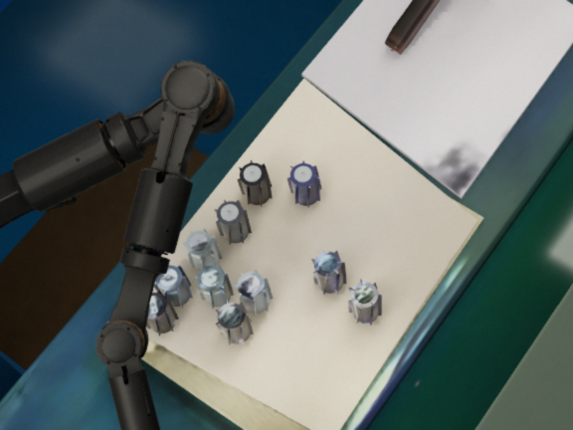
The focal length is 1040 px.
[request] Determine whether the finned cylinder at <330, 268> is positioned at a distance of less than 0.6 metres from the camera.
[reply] nope
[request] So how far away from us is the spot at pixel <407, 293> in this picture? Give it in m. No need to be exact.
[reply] 1.6 metres
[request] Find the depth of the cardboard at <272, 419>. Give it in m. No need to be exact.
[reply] 1.5 metres
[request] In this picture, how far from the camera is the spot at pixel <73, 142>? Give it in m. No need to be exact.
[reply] 1.3 metres
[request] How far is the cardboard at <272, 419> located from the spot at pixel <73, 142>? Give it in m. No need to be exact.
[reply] 0.5 metres
